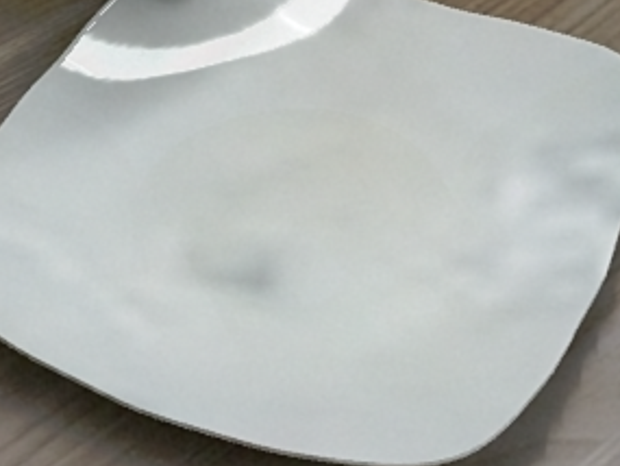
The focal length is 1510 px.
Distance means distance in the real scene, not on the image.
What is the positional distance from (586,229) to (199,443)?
0.143 metres

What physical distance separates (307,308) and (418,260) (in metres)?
0.042

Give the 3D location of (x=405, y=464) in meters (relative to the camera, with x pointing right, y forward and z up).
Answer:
(0.026, 0.421, -0.063)

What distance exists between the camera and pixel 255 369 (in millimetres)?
466

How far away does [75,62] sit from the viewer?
55.3 centimetres

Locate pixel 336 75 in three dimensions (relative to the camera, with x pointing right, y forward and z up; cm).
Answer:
(1.0, 56.1, 5.9)

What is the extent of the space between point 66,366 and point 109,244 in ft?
0.206

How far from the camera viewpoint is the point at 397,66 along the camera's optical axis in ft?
1.838

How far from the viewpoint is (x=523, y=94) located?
541 millimetres

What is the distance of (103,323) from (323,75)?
14.1 centimetres

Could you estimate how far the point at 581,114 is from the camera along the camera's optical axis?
529 millimetres

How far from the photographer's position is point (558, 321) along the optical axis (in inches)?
18.45

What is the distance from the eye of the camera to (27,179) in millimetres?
516

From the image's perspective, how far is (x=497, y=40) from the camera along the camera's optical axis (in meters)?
0.557
